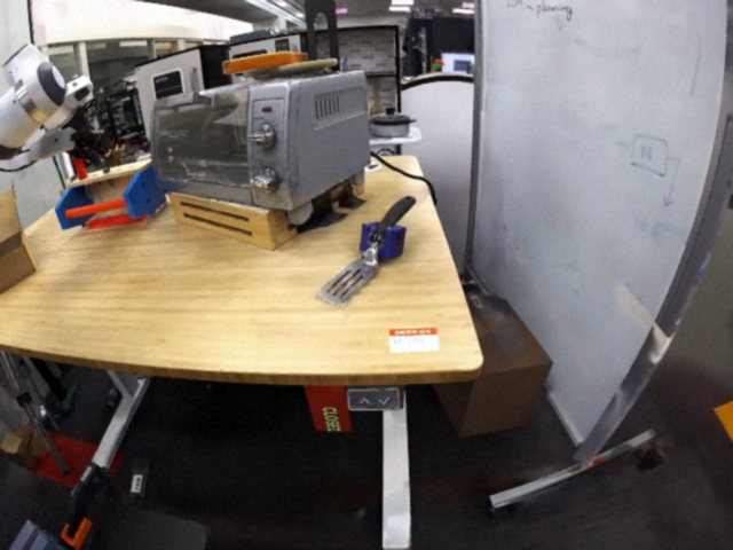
When the black bookend seen at (318, 8) and the toy bread slice seen at (251, 61) are compared by camera distance, the farther is the black bookend.
In camera coordinates, the metal spatula seen at (377, 234) has a depth of 498 millimetres.
Depth comparison of the silver toaster oven seen at (199, 142) and pixel (364, 377): the farther is the silver toaster oven seen at (199, 142).
From the camera's viewpoint, the closer of the wooden slatted crate seen at (275, 221) and the plate seen at (320, 65) is the plate.
Relative to the camera, pixel (490, 410) sits at a depth of 1049 millimetres.
